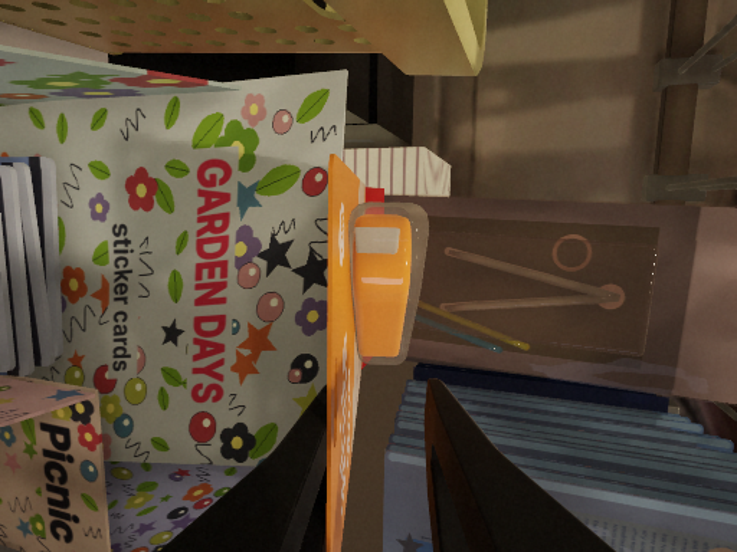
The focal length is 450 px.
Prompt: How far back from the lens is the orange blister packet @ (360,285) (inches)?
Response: 5.0 inches

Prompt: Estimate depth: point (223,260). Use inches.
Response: 5.5 inches

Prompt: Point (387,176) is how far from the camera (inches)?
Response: 13.0 inches

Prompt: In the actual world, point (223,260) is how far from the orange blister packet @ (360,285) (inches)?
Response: 1.8 inches

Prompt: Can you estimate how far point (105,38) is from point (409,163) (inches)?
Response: 7.7 inches

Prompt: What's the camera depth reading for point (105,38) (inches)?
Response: 7.5 inches

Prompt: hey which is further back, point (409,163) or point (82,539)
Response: point (409,163)

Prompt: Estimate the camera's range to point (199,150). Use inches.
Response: 5.5 inches

